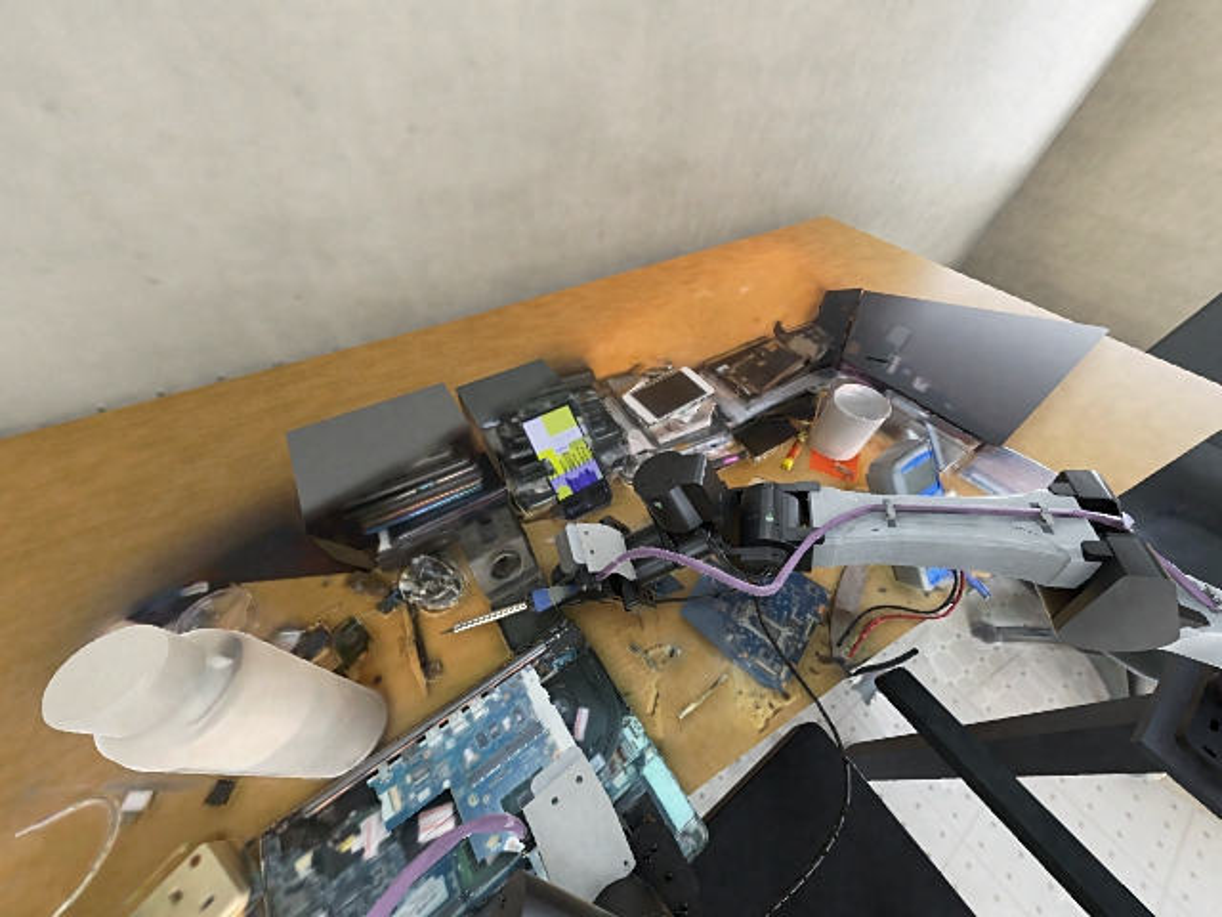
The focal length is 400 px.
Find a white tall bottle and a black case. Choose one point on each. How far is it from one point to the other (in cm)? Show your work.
White tall bottle: at (239, 698), depth ~ 23.9 cm
Black case: at (526, 474), depth ~ 54.3 cm
Offset in the image plane ~ 16.2 cm
Depth offset = 54.3 - 23.9 = 30.4 cm
Distance = sqrt(offset in the image plane**2 + depth offset**2) = sqrt(16.2**2 + 30.4**2) = 34.4 cm
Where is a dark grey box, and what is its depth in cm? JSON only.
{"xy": [348, 474], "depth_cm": 52.2}
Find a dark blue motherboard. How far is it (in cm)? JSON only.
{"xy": [736, 621], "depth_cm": 48.3}
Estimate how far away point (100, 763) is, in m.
0.375
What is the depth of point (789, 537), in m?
0.346
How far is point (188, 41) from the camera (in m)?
0.483
